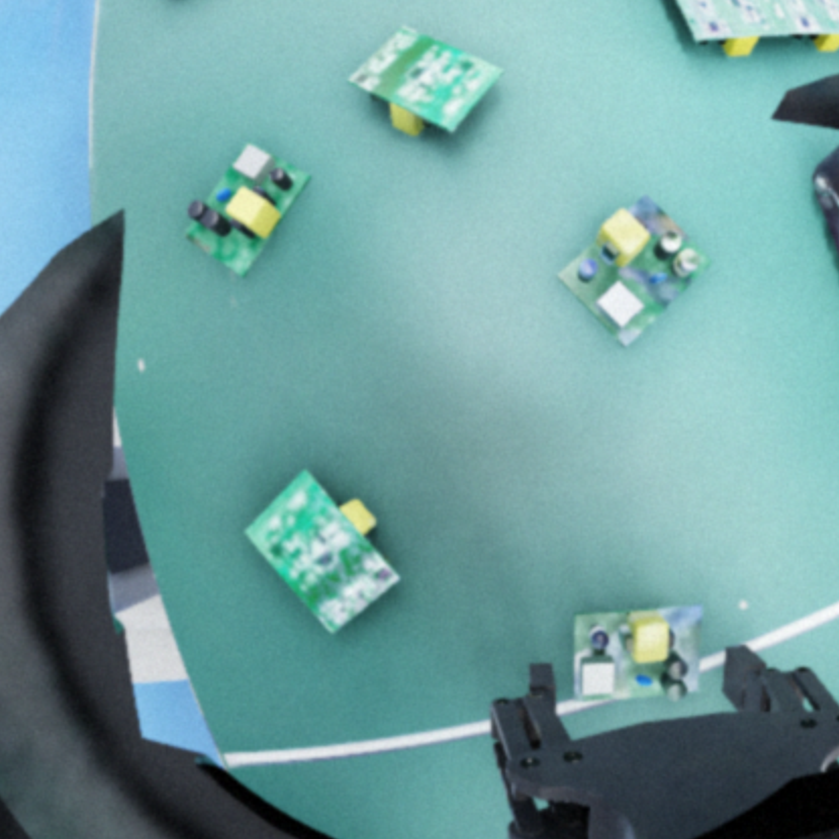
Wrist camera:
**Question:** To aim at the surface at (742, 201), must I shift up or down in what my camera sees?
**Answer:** up

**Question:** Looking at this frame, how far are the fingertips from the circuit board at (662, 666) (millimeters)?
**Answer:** 19 mm

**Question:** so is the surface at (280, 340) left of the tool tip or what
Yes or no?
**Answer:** yes

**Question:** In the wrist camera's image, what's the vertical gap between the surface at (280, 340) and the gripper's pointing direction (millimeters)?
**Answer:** 121 mm up

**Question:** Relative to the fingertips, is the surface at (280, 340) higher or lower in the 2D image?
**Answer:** higher

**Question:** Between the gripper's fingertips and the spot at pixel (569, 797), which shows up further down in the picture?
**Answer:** the spot at pixel (569, 797)

